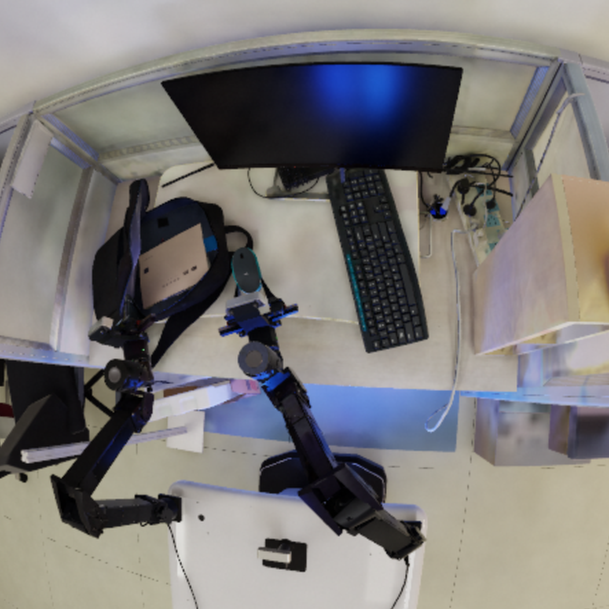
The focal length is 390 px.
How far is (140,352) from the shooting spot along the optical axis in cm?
76.3

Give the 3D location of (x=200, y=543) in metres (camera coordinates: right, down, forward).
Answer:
(-0.292, 0.634, 0.898)

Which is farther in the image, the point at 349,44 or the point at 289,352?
the point at 289,352

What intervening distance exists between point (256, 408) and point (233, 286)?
0.903m

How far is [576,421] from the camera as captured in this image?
0.955 metres

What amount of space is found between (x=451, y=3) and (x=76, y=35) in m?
0.749

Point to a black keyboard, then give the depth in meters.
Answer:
(382, 314), 0.867 meters

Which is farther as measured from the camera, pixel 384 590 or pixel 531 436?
pixel 531 436

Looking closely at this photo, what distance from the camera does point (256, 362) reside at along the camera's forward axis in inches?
26.66

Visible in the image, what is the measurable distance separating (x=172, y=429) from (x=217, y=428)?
0.218 m

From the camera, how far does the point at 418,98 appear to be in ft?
2.052

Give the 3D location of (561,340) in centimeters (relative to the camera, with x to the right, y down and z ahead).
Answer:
(44.8, 5.6, 58.5)

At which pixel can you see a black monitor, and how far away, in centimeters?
(388, 103), 65.6 centimeters

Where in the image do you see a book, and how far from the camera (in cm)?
[189, 257], 95.7 cm

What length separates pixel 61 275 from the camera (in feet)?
3.222

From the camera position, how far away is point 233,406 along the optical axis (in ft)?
5.704

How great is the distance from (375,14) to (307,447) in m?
0.774

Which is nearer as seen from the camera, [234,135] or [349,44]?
[349,44]

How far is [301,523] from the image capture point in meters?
0.867

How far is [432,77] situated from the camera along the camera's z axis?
56.9cm
